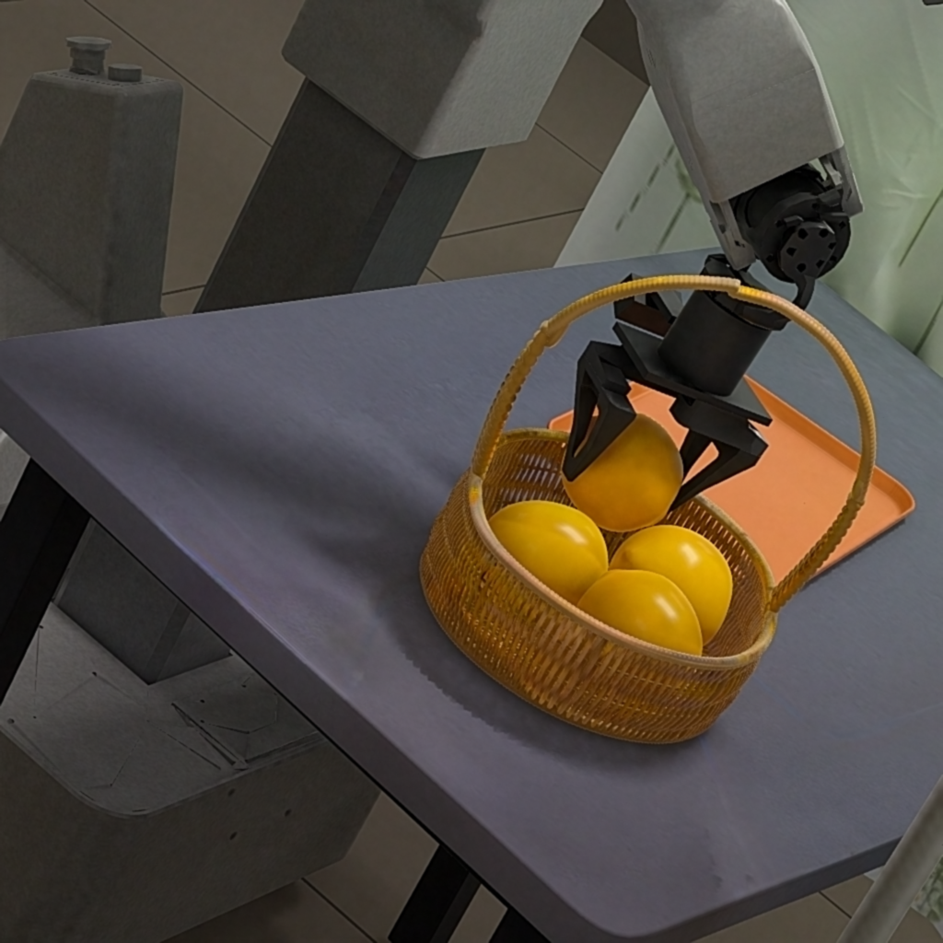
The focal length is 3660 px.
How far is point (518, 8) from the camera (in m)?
2.819
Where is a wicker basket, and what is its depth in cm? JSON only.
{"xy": [449, 558], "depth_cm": 233.1}
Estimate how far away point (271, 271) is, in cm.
296.9
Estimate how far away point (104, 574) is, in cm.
311.6
